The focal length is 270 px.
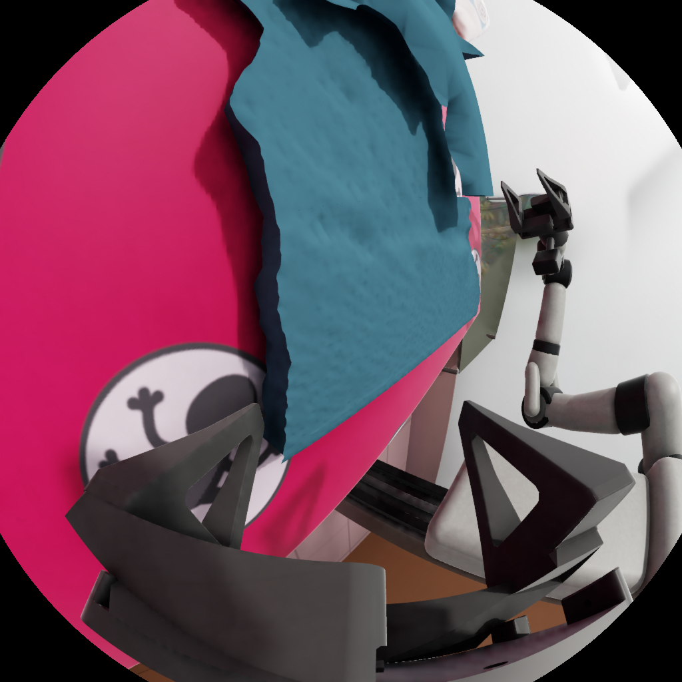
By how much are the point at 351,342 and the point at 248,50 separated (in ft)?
0.557

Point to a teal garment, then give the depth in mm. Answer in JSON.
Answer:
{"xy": [358, 155], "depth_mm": 117}

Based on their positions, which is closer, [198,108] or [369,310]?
[198,108]

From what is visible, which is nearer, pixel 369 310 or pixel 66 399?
pixel 66 399

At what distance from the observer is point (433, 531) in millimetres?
222

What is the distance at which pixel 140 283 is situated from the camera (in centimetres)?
7.8

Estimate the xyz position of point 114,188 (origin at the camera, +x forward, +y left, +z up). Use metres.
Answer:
(0.061, 0.081, 0.054)

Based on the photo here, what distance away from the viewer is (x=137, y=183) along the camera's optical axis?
6.7 cm

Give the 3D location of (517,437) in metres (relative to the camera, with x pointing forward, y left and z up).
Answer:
(0.064, -0.052, -0.028)

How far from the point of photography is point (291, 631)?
0.069ft

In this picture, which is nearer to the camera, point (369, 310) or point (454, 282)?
point (369, 310)

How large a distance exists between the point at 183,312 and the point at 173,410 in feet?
0.134

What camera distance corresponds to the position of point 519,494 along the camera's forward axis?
21.9 centimetres

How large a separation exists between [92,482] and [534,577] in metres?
0.116

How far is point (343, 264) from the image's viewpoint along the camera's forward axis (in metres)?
0.116

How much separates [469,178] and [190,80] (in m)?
0.193

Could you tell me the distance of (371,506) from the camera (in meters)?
0.370

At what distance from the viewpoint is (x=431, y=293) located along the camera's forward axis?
0.203m
